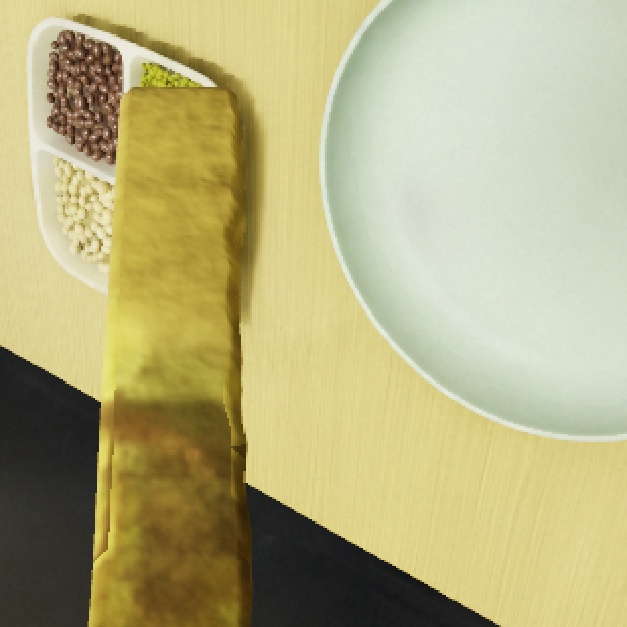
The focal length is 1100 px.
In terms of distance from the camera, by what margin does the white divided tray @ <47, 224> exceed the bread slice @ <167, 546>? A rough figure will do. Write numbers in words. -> Fifty-six centimetres
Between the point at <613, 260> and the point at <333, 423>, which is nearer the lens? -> The point at <613, 260>
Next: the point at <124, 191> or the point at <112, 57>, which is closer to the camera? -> The point at <124, 191>
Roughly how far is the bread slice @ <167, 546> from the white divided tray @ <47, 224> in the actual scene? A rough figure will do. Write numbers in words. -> Fifty-nine centimetres
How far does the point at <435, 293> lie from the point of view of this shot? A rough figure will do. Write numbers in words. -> Fifty-three centimetres
